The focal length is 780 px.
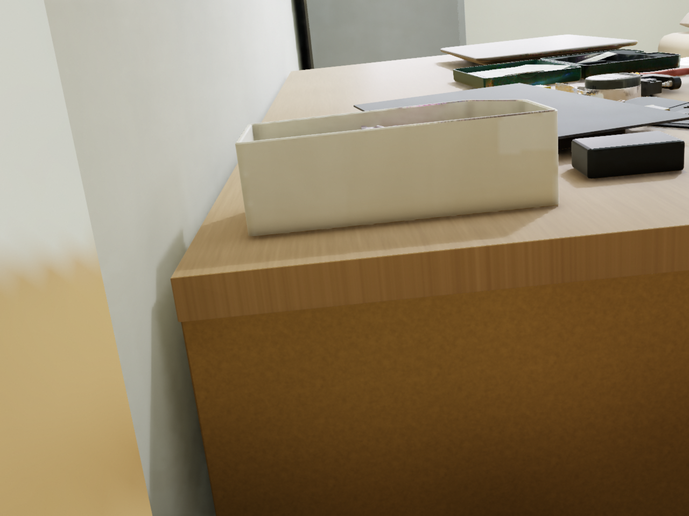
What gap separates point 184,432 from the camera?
17.29 inches

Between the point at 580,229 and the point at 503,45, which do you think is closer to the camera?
the point at 580,229

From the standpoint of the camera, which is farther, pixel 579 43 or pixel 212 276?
pixel 579 43

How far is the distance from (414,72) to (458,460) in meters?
1.018

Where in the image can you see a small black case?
(596, 151)

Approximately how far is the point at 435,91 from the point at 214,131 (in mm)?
494

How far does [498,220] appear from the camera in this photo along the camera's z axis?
0.442 metres

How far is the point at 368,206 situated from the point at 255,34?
2.352ft

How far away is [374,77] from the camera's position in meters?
1.350

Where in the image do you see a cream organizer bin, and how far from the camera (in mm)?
(320,188), 450 mm

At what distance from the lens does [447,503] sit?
0.452m

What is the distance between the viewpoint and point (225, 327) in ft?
1.363

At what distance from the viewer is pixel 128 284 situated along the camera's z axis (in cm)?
36.1

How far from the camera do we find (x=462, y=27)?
2.251 meters

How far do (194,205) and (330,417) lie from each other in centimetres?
18.7

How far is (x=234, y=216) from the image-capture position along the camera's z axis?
20.20 inches

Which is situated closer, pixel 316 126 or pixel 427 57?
pixel 316 126

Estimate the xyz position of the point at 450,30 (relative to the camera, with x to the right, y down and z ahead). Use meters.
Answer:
(0.306, -0.658, 2.250)

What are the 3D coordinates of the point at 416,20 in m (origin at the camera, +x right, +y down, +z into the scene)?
(0.207, -0.686, 2.239)
